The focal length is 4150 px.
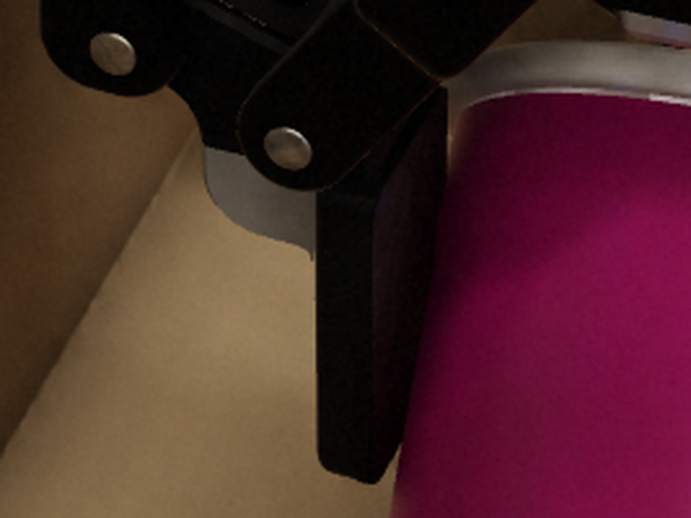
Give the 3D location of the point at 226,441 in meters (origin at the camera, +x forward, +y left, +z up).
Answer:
(0.527, 0.015, -0.023)

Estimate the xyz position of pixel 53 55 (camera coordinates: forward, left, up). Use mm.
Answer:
(399, 28, 20)

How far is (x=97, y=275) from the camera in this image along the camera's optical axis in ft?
1.79

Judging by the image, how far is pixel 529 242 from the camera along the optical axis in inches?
15.80

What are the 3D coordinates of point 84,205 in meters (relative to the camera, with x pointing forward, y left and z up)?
(0.535, 0.034, 0.007)

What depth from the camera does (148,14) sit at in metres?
0.39

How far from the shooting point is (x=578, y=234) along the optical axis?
396 millimetres

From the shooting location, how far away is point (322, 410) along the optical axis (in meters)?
0.42

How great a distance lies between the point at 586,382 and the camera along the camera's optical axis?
0.39 m

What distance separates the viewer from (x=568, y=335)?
1.295 feet

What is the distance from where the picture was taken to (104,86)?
399 mm

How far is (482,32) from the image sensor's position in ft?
1.23
